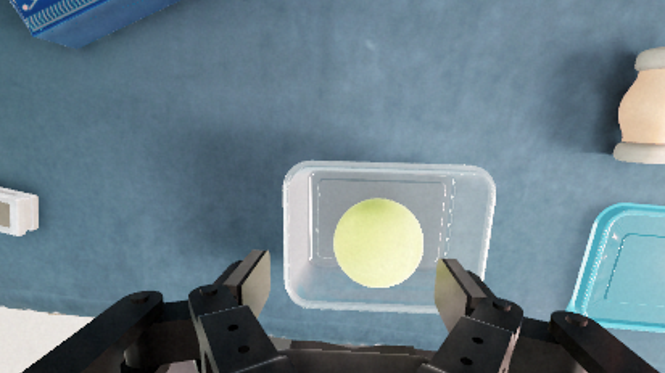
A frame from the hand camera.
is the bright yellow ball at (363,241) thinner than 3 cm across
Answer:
No.
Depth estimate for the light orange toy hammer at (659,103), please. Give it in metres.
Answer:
Approximately 0.215 m.
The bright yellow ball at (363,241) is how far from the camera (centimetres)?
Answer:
It's about 21.7 cm away.
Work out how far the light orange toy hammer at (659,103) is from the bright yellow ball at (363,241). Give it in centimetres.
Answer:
Just about 21.0 cm.
